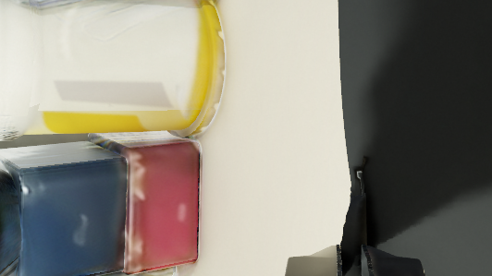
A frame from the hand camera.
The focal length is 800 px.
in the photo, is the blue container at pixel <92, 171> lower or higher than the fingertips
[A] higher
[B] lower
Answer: [A] higher
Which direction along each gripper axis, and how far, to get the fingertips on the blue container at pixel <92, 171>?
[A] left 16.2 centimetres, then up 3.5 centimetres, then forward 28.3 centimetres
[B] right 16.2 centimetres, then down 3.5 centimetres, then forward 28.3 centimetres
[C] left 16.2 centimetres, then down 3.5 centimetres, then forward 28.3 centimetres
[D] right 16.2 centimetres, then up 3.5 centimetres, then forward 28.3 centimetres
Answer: [C] left 16.2 centimetres, then down 3.5 centimetres, then forward 28.3 centimetres
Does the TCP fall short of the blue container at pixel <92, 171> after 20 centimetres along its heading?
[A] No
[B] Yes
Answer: [B] Yes
